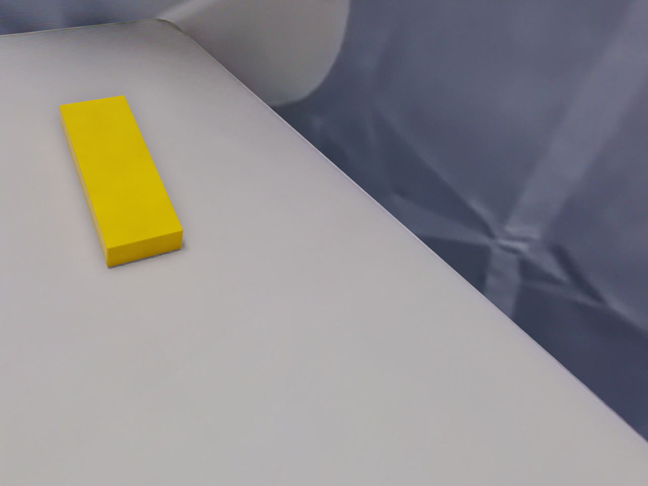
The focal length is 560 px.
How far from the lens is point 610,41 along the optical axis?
22.3 cm

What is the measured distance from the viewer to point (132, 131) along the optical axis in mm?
266

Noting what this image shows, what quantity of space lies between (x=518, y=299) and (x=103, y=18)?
0.33m

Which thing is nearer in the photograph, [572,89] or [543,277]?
[572,89]

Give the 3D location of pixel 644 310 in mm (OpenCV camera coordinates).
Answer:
(153, 32, 269)

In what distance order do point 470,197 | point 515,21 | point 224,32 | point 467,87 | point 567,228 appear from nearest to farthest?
point 515,21 < point 567,228 < point 467,87 < point 470,197 < point 224,32

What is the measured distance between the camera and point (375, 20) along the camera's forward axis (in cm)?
33.1

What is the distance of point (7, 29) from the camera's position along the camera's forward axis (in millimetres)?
352

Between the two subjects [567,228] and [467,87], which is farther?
[467,87]

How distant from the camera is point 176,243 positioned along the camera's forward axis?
234mm

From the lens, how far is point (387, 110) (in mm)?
372

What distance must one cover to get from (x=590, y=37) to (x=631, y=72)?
0.87 inches

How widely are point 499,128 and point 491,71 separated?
1.21 inches

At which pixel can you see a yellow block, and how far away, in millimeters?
(101, 159), 247 millimeters

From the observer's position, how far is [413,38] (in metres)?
0.32

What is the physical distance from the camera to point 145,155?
257mm

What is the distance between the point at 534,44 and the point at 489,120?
0.05m

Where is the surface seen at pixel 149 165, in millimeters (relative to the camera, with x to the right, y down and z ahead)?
(-78, -35, 252)
